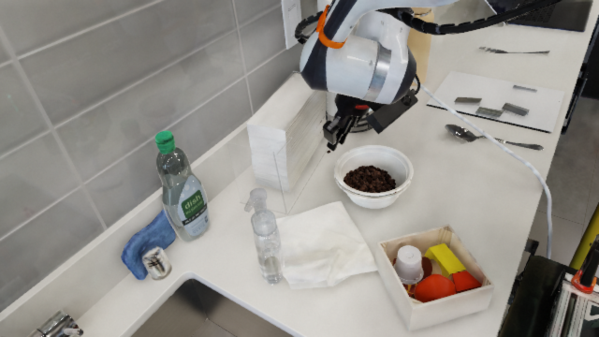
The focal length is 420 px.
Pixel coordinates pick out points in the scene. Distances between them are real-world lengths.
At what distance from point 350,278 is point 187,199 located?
12.54 inches

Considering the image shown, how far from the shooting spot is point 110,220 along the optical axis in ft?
2.332

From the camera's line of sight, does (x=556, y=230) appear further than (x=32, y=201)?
Yes

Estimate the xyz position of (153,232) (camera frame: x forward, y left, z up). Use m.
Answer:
(0.759, 0.262, -0.116)

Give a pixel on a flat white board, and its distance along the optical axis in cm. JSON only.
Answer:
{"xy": [524, 111], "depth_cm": 104.7}

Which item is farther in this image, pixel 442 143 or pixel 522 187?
pixel 442 143

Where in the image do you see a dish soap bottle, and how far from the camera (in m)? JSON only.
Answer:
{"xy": [186, 212], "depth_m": 0.764}

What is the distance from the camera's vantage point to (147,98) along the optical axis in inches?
27.61

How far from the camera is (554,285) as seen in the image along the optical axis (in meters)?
0.725

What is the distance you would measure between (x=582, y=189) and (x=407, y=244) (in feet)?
5.851

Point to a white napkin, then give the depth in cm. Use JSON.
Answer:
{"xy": [331, 240], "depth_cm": 76.8}

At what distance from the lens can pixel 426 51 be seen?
3.802ft

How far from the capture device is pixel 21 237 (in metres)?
0.589

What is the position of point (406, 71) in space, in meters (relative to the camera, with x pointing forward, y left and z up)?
(0.651, -0.166, 0.150)

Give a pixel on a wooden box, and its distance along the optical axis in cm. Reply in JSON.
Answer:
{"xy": [400, 297], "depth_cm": 63.9}

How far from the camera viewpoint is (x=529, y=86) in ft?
3.801

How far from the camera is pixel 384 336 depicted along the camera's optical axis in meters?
0.633

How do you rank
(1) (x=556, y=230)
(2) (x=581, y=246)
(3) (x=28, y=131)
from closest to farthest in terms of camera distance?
1. (3) (x=28, y=131)
2. (2) (x=581, y=246)
3. (1) (x=556, y=230)

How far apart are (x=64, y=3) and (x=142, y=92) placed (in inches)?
6.91

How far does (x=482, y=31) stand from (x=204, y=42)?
111.6 cm

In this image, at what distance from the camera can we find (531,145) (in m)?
0.960
